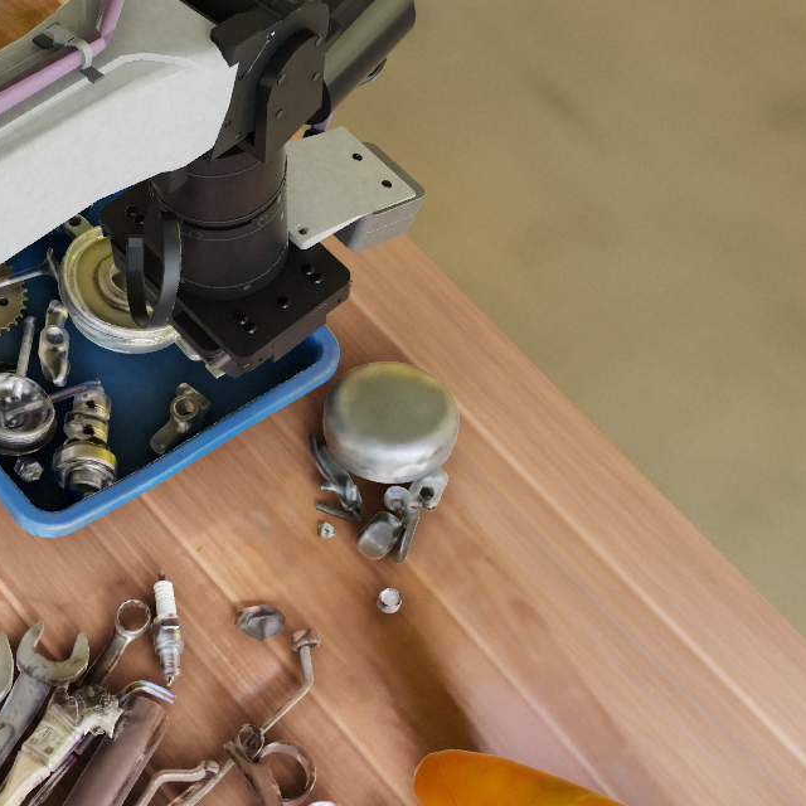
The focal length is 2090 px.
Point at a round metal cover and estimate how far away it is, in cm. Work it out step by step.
Position in the image: (394, 433)
Opposite edges: (322, 422), (459, 422)
Size in pixels = 459 - 322 = 137 px
Actual size ≈ 6.6 cm
Depth = focal length × actual size / size in pixels = 2090 × 6.6 / 137 = 100.7 cm
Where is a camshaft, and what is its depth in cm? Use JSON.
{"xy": [88, 461], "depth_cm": 98.7}
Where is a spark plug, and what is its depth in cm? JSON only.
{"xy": [165, 636], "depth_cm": 96.0}
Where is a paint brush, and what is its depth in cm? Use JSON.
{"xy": [49, 749], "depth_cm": 91.5}
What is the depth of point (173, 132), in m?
0.73
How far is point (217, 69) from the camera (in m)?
0.73
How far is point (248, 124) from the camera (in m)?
0.78
